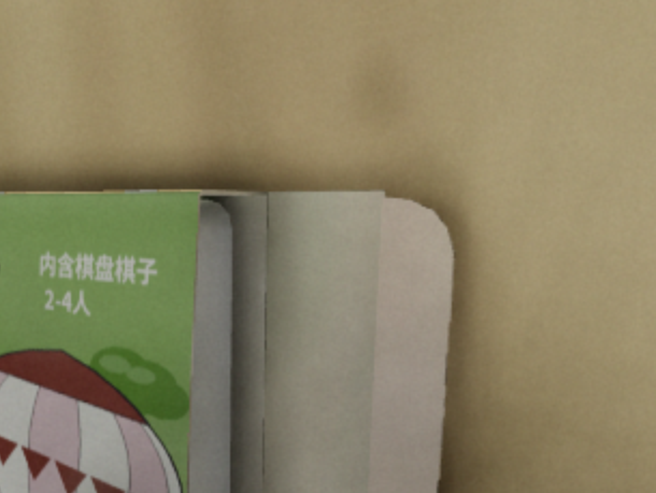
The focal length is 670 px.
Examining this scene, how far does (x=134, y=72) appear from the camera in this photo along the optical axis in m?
0.13

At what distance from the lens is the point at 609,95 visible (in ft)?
0.32

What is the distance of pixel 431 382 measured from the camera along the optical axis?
0.341ft

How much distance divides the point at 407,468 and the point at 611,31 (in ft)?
0.22

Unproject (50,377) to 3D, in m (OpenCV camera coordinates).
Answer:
(-0.048, 0.023, 0.108)

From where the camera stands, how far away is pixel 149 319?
0.10 m

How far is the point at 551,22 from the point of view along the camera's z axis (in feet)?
0.33

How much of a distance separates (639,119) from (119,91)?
3.43 inches

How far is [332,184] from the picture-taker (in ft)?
0.37

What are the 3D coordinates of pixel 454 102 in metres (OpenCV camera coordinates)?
(0.017, -0.020, 0.106)

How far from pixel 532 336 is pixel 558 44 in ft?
0.13

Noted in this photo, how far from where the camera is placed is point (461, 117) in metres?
0.10

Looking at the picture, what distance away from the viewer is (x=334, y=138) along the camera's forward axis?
0.11m

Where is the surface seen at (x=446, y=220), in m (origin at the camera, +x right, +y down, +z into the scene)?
(0.017, -0.003, 0.107)

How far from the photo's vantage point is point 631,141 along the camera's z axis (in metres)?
0.10
